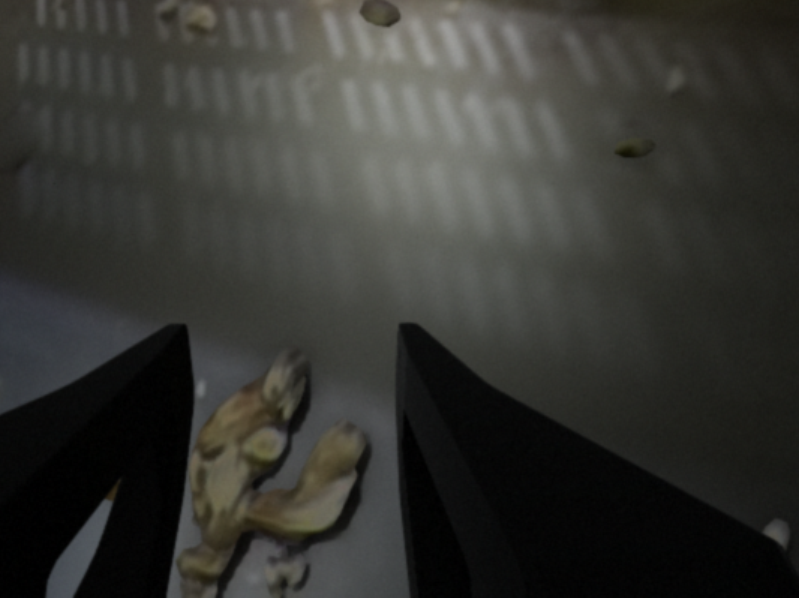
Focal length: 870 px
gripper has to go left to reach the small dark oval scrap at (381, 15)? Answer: No
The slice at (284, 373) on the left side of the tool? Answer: Yes
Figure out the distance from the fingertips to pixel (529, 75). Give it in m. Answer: Close to 0.189m.
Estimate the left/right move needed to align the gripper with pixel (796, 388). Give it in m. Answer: About 0.128m right.
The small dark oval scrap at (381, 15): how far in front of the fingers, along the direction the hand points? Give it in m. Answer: Still 0.212m.
